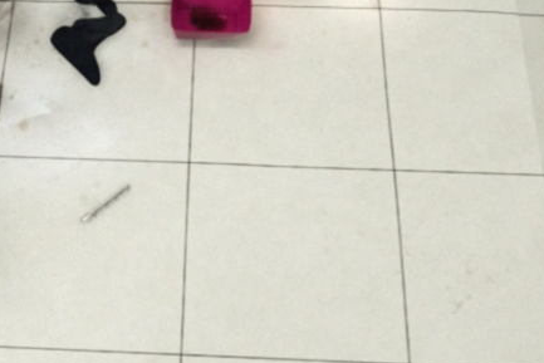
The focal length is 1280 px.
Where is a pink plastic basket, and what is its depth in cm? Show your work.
Pixel: (228, 8)
Edges: (171, 13), (251, 13)
Size in the image = 251 - 171 = 80 px
Real size ~ 17.2 cm
Distance from the camera = focal length * real size / size in the image = 1280 * 17.2 / 80 = 275.2 cm
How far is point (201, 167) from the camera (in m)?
2.545
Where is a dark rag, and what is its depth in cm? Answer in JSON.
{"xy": [83, 40], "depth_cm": 273.3}
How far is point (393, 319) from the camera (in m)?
2.325
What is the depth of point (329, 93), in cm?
264.6
